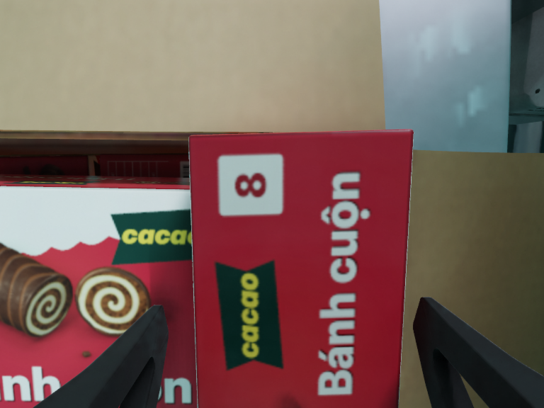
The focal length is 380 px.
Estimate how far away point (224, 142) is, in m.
0.098
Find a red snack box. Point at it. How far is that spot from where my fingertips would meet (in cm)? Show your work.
Where the fingertips would meet: at (290, 314), depth ≈ 12.0 cm
Red snack box: at (324, 286), depth ≈ 10.4 cm
Ahead = object depth - fingertip depth = 10.4 - 12.0 = -1.6 cm
Right of the fingertips ≈ 0.8 cm
Down from the fingertips ≈ -1.2 cm
Straight-line distance = √(ahead² + right² + down²) = √((-1.6)² + 0.8² + (-1.2)²) = 2.2 cm
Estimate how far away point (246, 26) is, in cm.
14.7
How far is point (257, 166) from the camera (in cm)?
9.9
